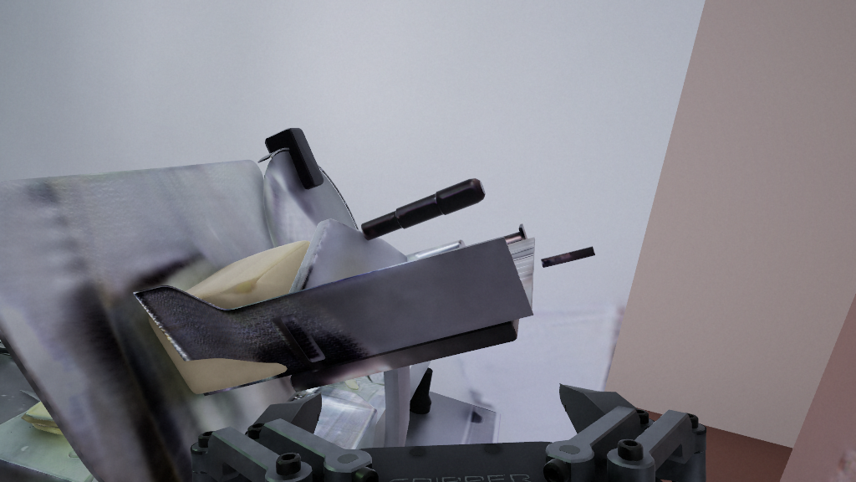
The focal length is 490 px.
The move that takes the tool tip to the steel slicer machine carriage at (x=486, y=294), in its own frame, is 3 cm to the right, 3 cm up and 9 cm forward.
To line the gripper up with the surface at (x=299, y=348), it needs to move 10 cm to the left.
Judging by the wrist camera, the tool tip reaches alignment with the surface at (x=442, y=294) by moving up.
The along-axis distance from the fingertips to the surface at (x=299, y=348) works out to 13 cm.
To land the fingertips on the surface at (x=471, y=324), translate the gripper 3 cm to the right, 1 cm up and 10 cm forward.
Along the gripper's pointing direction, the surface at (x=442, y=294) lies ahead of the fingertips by 10 cm.
